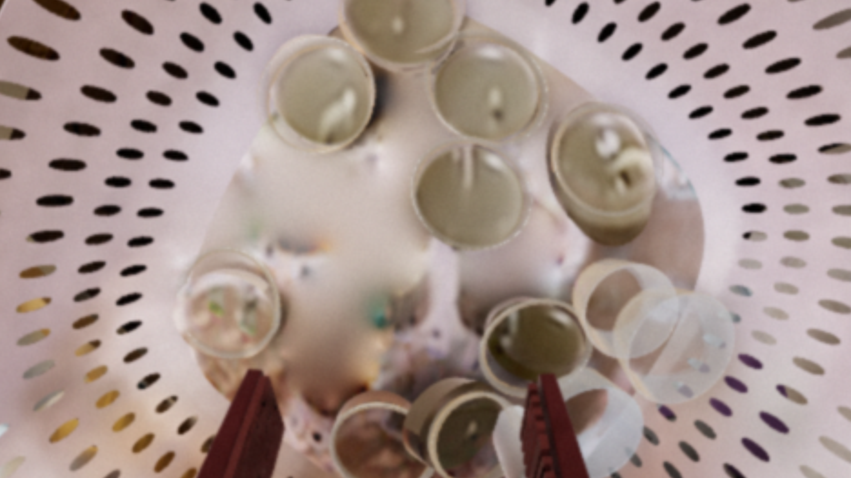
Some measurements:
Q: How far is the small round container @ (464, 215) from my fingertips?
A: around 3 inches
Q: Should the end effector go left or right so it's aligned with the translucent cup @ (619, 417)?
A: right
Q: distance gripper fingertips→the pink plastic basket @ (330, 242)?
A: around 4 inches
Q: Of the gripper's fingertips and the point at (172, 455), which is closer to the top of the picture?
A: the gripper's fingertips
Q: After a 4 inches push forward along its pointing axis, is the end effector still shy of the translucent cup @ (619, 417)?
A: no
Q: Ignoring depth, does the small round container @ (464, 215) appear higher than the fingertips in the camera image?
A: yes
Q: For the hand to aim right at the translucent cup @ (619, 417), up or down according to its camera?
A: down
